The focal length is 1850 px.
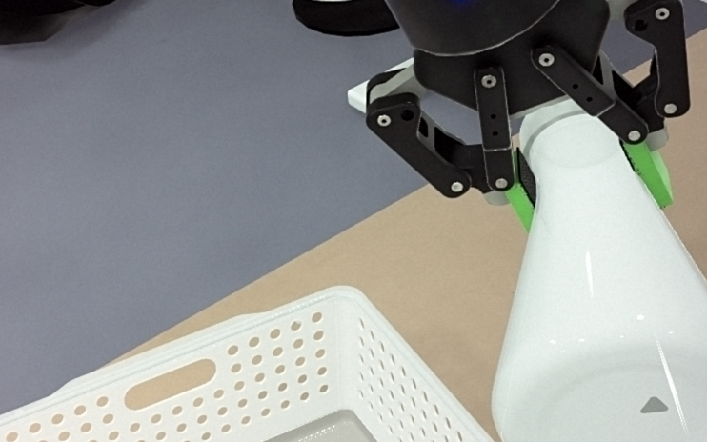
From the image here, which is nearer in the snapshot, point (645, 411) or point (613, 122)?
point (645, 411)

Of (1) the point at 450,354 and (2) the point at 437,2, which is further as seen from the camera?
(1) the point at 450,354

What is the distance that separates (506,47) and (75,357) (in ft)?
5.697

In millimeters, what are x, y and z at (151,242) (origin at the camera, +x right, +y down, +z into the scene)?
(-285, 30, 2610)

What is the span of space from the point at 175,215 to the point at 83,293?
0.204 metres

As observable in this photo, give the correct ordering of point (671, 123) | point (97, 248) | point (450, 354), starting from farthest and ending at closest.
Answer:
point (97, 248) > point (671, 123) > point (450, 354)

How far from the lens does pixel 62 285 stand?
254.7 cm

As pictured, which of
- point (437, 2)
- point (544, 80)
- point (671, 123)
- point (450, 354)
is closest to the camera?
point (437, 2)

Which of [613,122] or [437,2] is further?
[613,122]

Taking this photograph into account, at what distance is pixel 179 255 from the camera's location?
2.577 metres

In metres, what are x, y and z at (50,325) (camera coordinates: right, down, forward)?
(-0.407, 0.140, 2.477)

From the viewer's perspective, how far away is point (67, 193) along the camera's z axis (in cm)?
273.0

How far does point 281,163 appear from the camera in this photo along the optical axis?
8.993 feet

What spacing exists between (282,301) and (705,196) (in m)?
0.260

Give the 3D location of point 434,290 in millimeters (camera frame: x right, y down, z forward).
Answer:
(46, 39, 1052)

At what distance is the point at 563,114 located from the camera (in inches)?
31.77

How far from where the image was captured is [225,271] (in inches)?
99.94

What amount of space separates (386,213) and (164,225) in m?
1.552

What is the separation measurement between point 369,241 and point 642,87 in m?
0.341

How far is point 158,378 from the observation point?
101.1 cm

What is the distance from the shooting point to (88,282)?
254.7 centimetres

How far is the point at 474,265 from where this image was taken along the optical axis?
1.067 m

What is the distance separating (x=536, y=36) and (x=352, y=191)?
1917 millimetres
